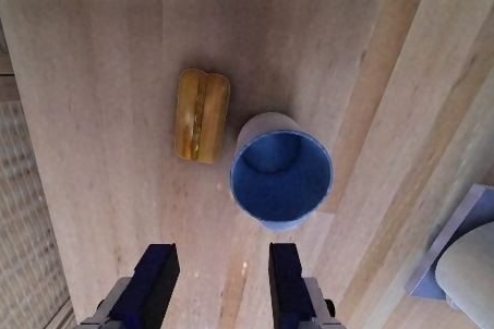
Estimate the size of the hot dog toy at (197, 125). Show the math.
Physical size: about 9.0 cm
Edges: (192, 161), (206, 74)
Apparent size = sqrt((206 - 192)^2 + (161 - 74)^2) = 88 px
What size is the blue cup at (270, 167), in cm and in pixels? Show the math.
Physical size: about 8.9 cm
Edges: (237, 139), (317, 206)
Apparent size = sqrt((317 - 237)^2 + (206 - 139)^2) = 104 px
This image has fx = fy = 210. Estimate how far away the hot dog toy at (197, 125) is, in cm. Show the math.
Depth = focal length * physical size / apparent size = 210 * 9.0 / 88 = 21.5 cm
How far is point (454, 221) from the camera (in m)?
0.298
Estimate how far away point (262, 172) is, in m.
0.269
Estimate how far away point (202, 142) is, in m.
0.230
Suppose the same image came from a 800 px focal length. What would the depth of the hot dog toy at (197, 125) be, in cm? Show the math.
Depth = focal length * physical size / apparent size = 800 * 9.0 / 88 = 81.8 cm
